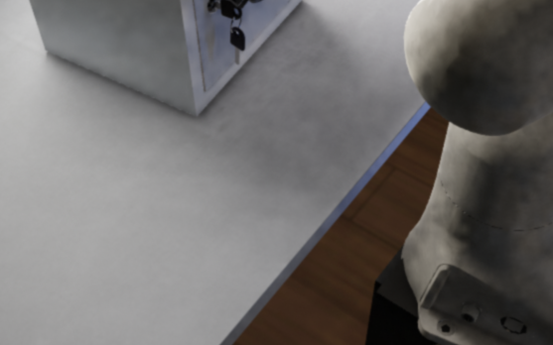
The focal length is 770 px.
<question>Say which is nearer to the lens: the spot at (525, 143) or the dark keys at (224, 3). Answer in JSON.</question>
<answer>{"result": "spot at (525, 143)"}</answer>
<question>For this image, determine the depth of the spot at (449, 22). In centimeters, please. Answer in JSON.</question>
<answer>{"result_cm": 42.4}</answer>
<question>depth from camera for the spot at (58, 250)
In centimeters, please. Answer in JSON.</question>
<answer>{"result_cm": 77.4}</answer>
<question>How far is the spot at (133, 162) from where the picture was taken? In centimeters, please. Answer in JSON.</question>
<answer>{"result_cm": 84.6}</answer>
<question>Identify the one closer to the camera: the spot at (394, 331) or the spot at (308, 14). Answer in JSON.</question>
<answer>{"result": "spot at (394, 331)"}</answer>
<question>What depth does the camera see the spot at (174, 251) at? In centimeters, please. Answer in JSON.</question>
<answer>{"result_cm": 77.1}</answer>
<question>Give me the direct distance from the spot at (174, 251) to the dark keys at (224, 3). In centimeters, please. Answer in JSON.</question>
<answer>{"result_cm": 26.1}</answer>
